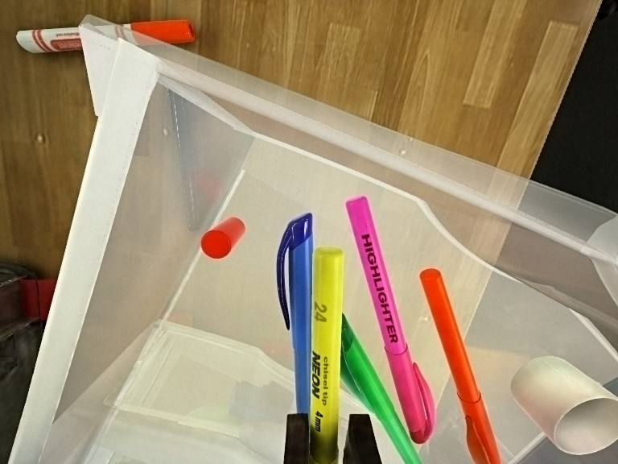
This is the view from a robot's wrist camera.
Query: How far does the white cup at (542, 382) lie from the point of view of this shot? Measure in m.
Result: 0.117
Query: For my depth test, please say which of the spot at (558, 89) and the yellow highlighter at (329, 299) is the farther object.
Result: spot at (558, 89)
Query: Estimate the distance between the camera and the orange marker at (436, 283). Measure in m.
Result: 0.103
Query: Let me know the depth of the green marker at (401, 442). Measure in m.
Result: 0.126
